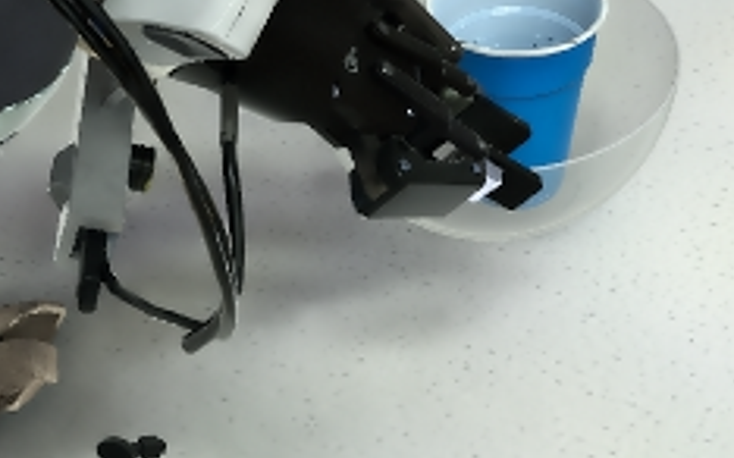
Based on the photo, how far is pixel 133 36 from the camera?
420 mm

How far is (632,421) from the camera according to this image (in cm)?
56.1

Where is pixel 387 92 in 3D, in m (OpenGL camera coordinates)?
(0.009, 0.056, -0.494)

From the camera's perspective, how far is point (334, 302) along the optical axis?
63.1 cm

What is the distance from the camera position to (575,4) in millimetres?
631

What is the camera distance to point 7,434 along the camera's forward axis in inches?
23.16

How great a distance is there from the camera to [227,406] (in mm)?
589

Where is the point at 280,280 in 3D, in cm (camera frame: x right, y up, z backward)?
(-4.5, -2.7, -64.6)

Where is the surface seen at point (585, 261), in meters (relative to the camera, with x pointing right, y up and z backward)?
(0.116, -0.018, -0.637)

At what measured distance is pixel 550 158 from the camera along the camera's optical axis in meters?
0.64

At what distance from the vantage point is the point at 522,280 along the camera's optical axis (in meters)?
0.63

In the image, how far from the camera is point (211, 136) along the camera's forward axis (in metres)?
0.74

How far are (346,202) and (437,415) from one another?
0.523 ft
